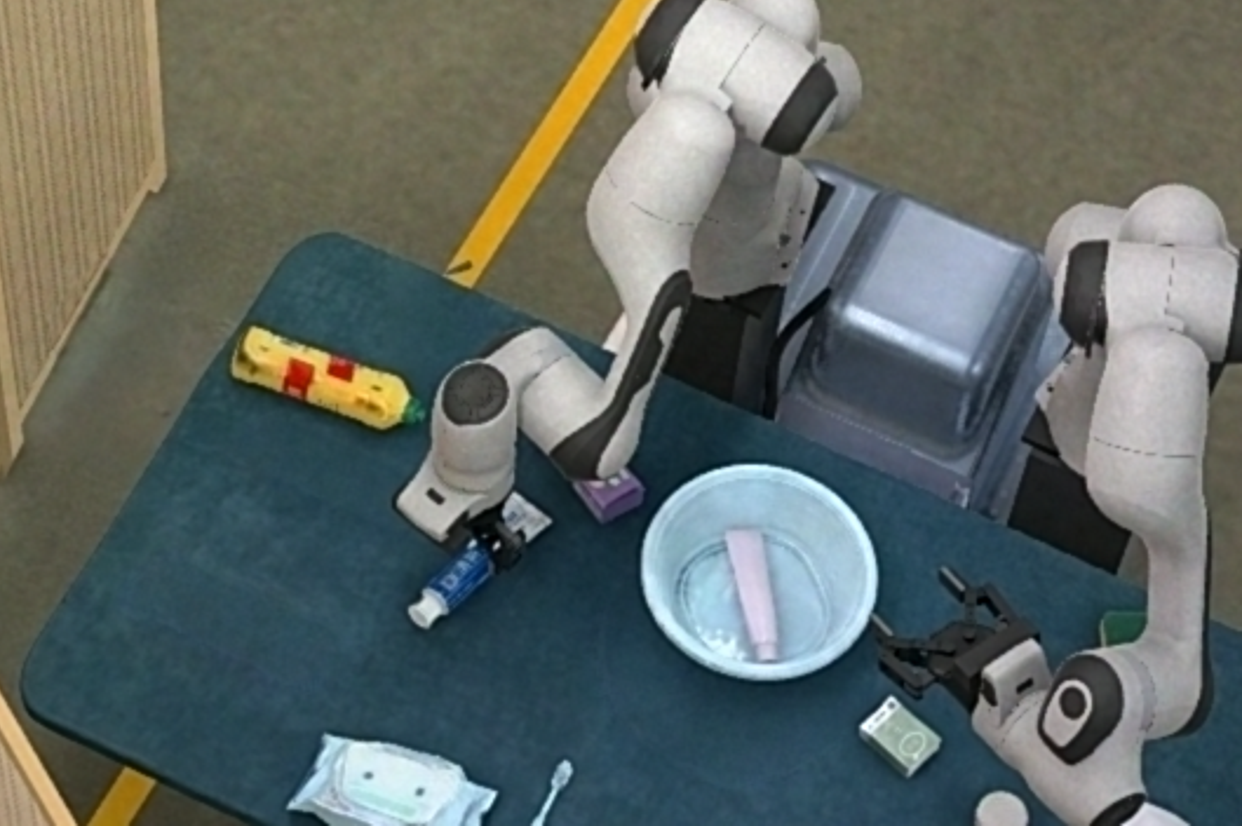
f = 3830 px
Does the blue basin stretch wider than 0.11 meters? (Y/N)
Y
